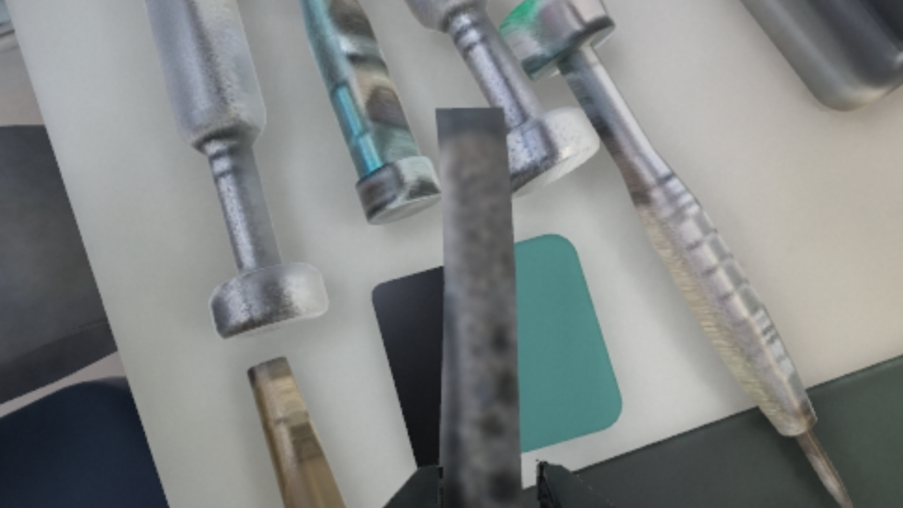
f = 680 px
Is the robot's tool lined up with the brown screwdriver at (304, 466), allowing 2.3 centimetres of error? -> nope
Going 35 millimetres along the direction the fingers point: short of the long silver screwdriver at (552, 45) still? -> yep
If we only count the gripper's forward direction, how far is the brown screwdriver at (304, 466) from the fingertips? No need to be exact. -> 4 centimetres
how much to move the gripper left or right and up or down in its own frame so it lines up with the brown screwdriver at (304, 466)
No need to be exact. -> left by 3 centimetres; down by 4 centimetres
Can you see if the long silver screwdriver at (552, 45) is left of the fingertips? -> nope
